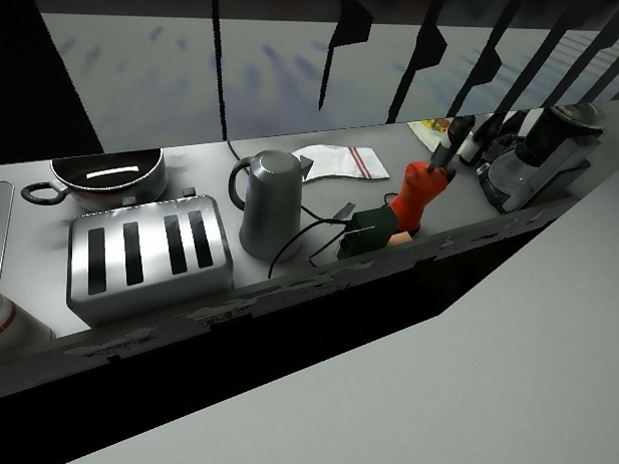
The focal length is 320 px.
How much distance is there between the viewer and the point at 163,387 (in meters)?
1.038

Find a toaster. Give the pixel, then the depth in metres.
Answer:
(195, 261), 0.607 metres

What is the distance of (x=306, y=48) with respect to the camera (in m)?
0.495

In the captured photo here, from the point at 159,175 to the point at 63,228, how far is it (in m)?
0.252

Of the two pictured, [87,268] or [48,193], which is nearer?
[87,268]

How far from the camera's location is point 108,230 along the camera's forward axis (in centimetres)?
61.9

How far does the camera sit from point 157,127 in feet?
1.104

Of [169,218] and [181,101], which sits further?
[169,218]

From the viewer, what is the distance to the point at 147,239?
24.43 inches

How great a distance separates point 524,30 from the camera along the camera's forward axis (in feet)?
2.393

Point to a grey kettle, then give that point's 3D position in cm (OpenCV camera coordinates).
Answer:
[262,227], at (-10.7, -1.1, 74.1)

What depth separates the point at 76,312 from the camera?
0.537m

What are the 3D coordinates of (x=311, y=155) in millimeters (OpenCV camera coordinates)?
(10, -263, 1082)

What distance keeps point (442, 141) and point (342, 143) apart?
0.356 m

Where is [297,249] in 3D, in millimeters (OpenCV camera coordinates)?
(-30, 44, 866)

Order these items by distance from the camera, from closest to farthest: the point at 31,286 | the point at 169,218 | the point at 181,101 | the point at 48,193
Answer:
the point at 181,101
the point at 169,218
the point at 31,286
the point at 48,193

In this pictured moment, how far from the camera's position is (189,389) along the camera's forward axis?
3.860 ft

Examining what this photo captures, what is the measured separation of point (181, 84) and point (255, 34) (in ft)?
0.604

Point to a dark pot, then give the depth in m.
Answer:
[159,179], 0.853 m

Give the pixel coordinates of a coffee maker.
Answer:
[562, 169]

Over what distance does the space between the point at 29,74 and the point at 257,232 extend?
54.1 centimetres
